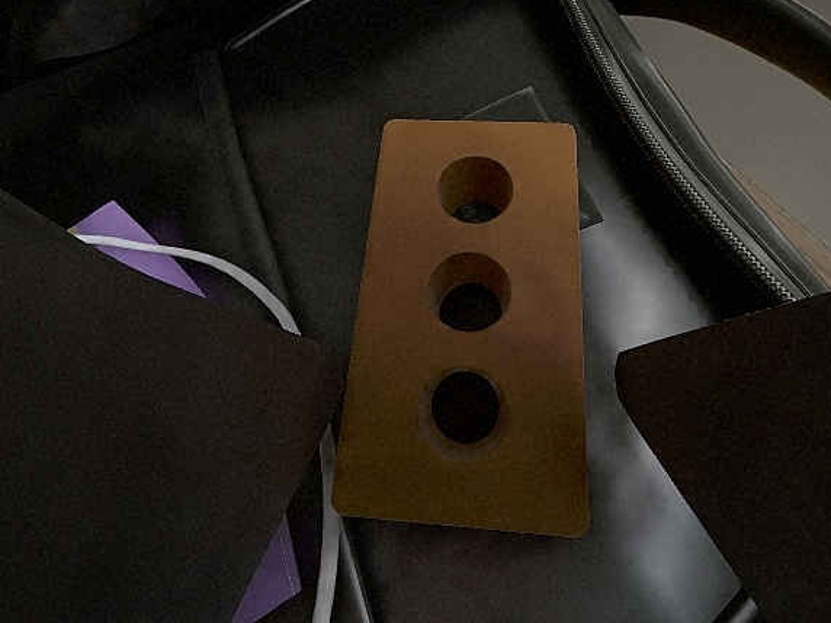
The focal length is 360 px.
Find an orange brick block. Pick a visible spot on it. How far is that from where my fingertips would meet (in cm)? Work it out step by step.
Where the fingertips would meet: at (478, 368), depth ~ 9.8 cm
Orange brick block: at (551, 498), depth ~ 7.5 cm
Forward = object depth - fingertip depth = 7.5 - 9.8 = -2.3 cm
Right of the fingertips ~ 1.3 cm
Down from the fingertips ~ 2.1 cm
Total distance = sqrt(forward**2 + right**2 + down**2) = sqrt((-2.3)**2 + 1.3**2 + 2.1**2) = 3.4 cm
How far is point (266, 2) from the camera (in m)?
0.174
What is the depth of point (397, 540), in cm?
9.7
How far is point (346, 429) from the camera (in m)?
0.080
